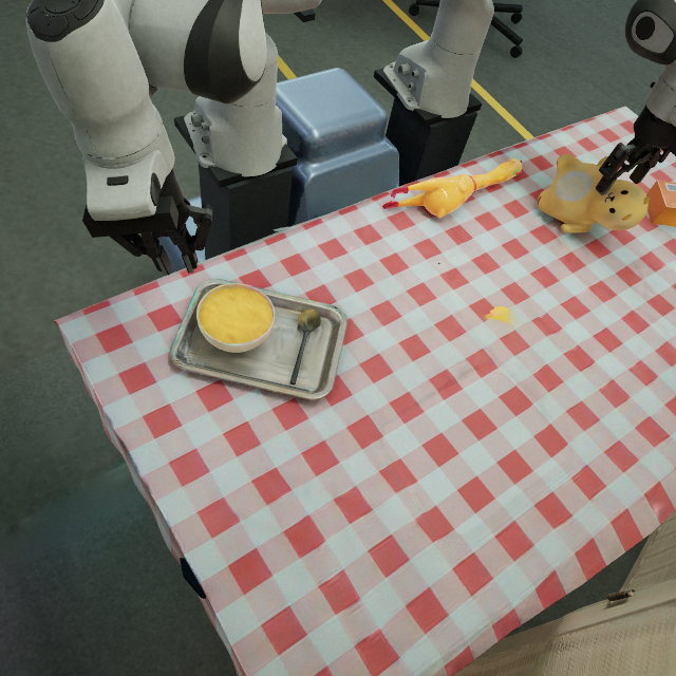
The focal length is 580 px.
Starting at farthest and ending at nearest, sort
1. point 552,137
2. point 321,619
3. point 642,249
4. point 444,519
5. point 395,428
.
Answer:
point 552,137, point 642,249, point 395,428, point 444,519, point 321,619

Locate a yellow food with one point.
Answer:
(225, 321)

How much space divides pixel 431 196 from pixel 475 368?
35.3 cm

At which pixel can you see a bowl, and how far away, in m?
(237,346), 0.843 m

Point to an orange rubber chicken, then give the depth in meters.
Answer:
(446, 201), 1.090 meters

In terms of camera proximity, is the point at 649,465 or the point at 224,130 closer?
the point at 649,465

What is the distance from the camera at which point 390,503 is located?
79.6 cm

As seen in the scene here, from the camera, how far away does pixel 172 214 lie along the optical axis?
1.974 feet

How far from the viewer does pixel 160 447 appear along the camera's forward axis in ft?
2.610

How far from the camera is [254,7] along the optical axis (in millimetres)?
554

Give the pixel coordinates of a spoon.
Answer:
(306, 325)

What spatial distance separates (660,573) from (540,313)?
2.577 feet

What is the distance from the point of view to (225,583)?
27.98 inches

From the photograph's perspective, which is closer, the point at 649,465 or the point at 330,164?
the point at 649,465

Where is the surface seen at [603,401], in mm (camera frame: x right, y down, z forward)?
(432, 104, 942)

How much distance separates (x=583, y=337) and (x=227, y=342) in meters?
0.615

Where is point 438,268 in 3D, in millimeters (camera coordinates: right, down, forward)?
(184, -127, 1059)

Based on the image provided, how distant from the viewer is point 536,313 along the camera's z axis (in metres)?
1.029

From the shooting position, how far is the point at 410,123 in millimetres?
1356

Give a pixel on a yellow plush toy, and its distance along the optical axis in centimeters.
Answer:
(626,209), 103.8 centimeters

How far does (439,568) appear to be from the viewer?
0.756 metres

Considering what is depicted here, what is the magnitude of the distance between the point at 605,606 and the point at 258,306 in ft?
1.991
